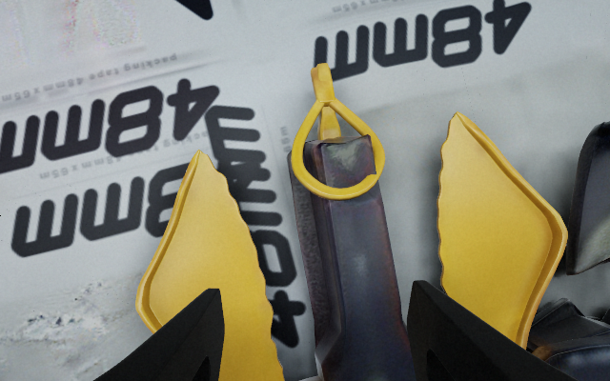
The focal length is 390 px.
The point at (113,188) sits 16.5 centimeters from the camera.
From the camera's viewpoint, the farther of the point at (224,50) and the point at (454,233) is the point at (224,50).
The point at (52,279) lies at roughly 16.0 centimeters from the camera.
